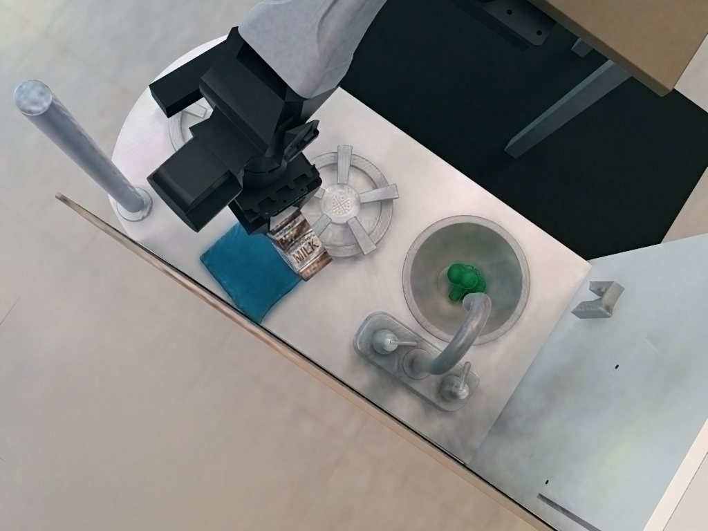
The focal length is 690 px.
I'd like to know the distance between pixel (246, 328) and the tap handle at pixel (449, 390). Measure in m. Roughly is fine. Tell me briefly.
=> About 0.35 m apart.
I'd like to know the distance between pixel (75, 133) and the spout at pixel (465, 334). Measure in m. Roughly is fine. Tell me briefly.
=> About 0.39 m apart.
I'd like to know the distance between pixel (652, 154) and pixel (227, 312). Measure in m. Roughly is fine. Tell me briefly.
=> About 1.18 m apart.
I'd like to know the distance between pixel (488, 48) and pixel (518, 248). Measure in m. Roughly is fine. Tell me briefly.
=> About 0.69 m apart.
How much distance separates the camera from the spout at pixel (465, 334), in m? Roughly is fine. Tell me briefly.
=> About 0.67 m from the camera.
